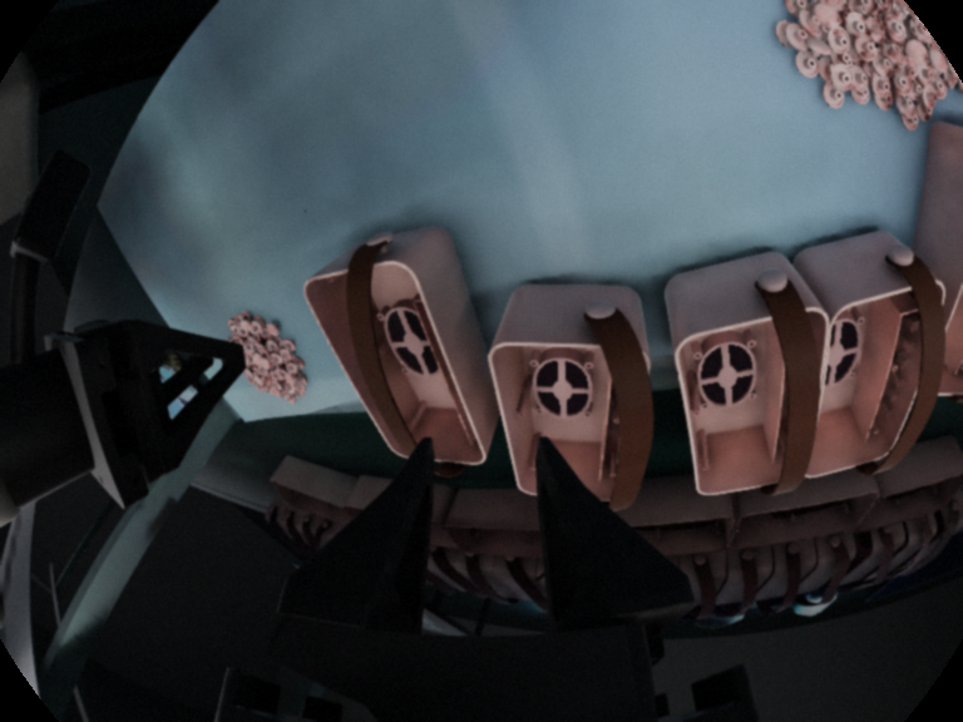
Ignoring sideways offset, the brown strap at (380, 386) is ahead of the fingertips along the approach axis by 7.2 cm.
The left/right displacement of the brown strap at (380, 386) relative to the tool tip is 5.8 cm left.
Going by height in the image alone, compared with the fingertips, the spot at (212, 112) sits higher.
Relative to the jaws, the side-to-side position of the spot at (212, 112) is 22.2 cm left.
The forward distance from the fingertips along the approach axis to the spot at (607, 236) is 12.3 cm.
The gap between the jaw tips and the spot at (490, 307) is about 14.9 cm.
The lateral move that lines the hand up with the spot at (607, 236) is 7.3 cm right.
